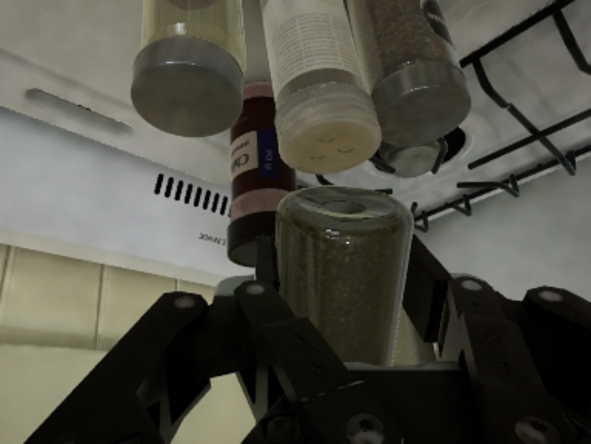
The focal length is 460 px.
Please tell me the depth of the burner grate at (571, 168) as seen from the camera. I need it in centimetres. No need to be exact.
49 centimetres
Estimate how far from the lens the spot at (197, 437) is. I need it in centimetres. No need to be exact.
42 centimetres
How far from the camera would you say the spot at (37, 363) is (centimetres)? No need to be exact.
35 centimetres
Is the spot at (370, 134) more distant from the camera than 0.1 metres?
yes
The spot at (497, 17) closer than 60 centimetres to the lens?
yes
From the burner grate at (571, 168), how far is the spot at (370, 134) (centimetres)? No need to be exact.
38 centimetres
